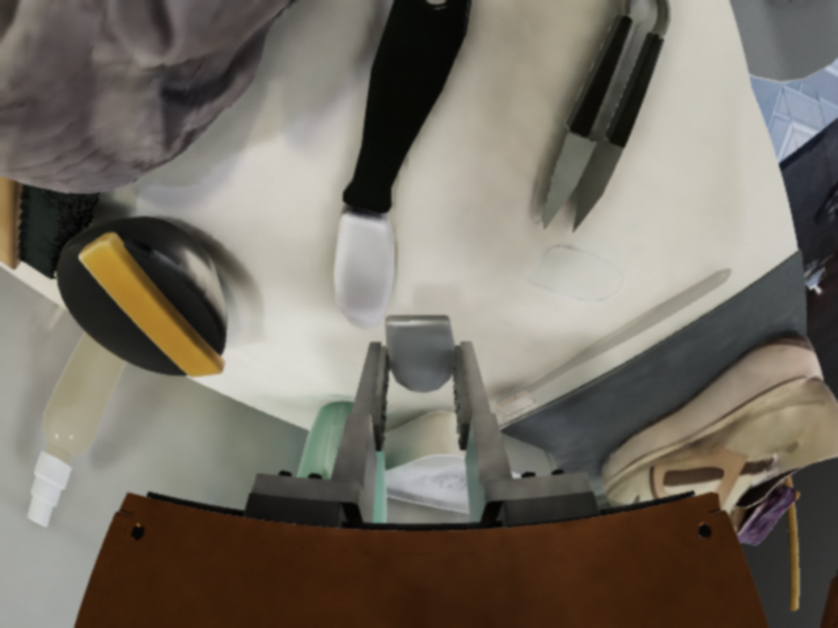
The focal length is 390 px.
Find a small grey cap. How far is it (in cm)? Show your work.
Position in the image: (420, 352)
Edges: (387, 353), (454, 353)
Size in pixels = 454 − 387 = 67 px
Real size ≈ 2.5 cm
Depth = focal length × real size ÷ size in pixels = 390 × 2.5 ÷ 67 = 14.6 cm
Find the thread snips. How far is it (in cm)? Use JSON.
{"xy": [576, 147], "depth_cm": 12.9}
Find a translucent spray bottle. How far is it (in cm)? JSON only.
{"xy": [89, 372], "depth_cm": 16.9}
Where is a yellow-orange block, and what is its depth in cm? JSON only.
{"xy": [169, 332], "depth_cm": 15.0}
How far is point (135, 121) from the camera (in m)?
0.083
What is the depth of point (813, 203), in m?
0.957
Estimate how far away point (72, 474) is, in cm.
16.7
